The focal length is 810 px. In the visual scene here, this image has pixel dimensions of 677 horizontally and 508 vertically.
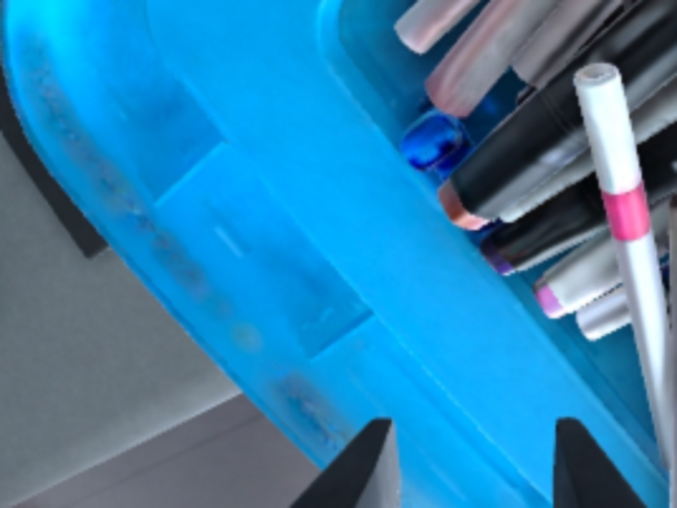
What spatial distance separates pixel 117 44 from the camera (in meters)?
0.205

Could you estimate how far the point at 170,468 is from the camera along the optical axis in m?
0.813

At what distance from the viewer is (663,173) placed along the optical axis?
0.165 metres

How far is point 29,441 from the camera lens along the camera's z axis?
22.75 inches

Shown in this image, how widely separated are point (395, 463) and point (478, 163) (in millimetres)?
84

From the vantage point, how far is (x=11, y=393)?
1.841 feet

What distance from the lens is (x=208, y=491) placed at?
81.7cm

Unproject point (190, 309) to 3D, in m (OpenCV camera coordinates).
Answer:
(-0.038, 0.014, 0.207)

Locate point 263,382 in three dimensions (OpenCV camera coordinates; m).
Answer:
(-0.020, 0.034, 0.213)

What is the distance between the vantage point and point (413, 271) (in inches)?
8.05

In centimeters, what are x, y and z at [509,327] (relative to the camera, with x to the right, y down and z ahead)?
(4.4, 1.9, 20.6)

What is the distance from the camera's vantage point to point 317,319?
22.6 cm

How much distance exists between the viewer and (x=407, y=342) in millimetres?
213
